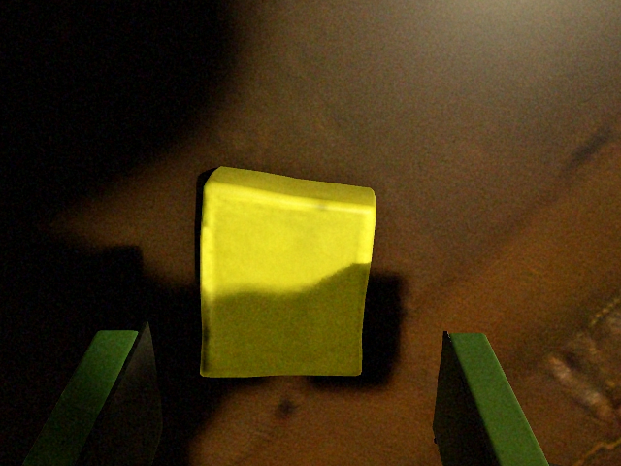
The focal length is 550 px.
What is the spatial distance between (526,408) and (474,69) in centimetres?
10.0

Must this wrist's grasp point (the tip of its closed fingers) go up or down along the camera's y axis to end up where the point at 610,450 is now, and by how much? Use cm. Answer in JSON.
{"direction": "down", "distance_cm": 4.2}

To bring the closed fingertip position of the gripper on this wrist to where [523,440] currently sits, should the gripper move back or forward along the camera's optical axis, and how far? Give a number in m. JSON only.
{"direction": "back", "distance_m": 0.030}

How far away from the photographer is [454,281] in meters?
0.14

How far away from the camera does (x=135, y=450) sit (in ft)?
0.28

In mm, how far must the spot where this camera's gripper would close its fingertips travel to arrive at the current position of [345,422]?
76

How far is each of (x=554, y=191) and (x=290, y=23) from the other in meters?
0.07

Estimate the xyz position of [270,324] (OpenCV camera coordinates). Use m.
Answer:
(-0.010, 0.023, 0.135)

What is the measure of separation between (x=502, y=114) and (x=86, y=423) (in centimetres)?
10.6

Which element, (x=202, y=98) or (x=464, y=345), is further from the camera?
(x=202, y=98)

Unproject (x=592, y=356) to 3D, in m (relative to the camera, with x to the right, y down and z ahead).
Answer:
(0.079, 0.035, 0.154)

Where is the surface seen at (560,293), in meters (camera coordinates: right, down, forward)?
(0.066, 0.016, 0.146)

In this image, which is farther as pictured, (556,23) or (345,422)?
(345,422)

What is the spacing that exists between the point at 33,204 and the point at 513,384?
0.460ft

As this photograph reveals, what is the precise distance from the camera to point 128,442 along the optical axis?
81 mm

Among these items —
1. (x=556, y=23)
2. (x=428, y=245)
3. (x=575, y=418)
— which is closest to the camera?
(x=556, y=23)

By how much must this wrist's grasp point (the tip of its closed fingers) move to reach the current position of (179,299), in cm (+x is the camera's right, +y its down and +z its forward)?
(-3.3, -0.6, 5.2)

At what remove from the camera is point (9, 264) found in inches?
5.81

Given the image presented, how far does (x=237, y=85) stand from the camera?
126 mm

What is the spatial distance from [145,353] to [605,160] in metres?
0.11

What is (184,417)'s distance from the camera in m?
0.17

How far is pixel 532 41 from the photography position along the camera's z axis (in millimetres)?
120

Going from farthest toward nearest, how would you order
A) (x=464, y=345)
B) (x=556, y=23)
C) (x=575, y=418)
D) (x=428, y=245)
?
(x=575, y=418), (x=428, y=245), (x=556, y=23), (x=464, y=345)

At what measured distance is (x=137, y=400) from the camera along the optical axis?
3.35 inches

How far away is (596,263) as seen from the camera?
0.14m

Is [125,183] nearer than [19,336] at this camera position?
Yes

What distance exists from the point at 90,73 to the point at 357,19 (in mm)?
62
